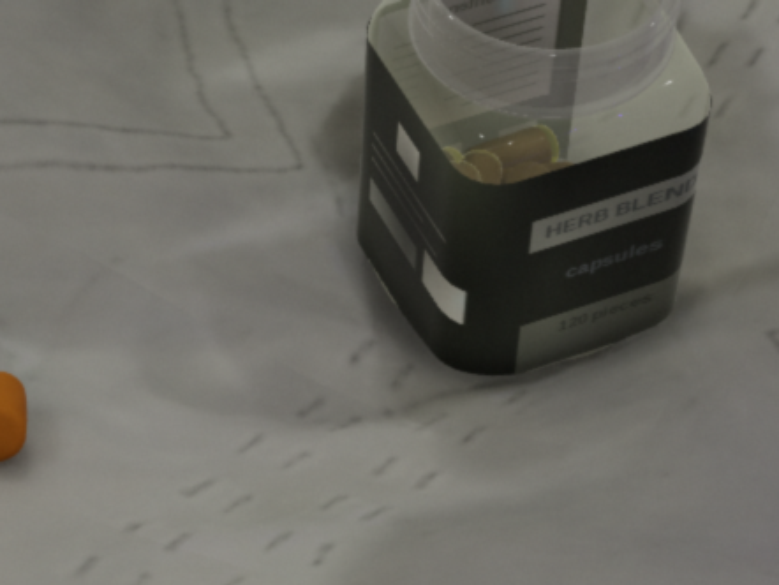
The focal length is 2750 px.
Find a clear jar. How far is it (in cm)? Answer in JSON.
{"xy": [482, 115], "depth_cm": 65.5}
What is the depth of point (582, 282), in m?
0.695
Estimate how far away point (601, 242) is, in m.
0.686
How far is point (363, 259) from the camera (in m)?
0.741
